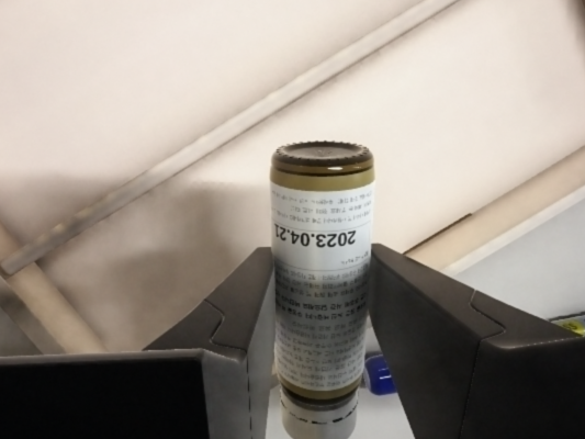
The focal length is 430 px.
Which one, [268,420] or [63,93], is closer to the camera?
[63,93]

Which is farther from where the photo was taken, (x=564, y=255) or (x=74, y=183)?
(x=564, y=255)

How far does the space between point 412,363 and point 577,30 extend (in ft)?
0.572

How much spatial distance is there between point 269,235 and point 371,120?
6.3cm

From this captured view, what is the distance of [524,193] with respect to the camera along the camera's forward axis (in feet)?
0.612

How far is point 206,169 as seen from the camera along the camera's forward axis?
6.73 inches

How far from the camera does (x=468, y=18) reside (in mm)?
174

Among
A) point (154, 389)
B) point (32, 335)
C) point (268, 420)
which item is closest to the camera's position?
point (154, 389)

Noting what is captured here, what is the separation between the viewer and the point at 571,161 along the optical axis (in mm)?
189

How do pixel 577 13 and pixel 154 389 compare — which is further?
pixel 577 13

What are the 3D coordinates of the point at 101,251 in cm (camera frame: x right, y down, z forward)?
(-7.7, 1.3, 17.1)

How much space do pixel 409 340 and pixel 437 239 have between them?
0.114 m

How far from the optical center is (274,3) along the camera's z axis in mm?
162

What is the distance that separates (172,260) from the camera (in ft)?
0.580

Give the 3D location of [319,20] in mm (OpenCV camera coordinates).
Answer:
(10, -76, 165)

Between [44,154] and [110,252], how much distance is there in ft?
0.146

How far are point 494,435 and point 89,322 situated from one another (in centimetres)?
16.2

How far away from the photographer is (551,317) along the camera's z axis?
8.45 inches

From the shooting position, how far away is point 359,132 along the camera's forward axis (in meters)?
0.177

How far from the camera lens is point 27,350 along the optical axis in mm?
177

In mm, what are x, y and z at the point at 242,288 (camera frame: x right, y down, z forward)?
(-9, 13, 81)

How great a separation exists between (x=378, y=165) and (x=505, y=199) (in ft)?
0.193

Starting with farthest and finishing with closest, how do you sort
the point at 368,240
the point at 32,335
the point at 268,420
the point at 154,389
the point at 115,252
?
the point at 268,420 > the point at 115,252 > the point at 32,335 > the point at 368,240 > the point at 154,389
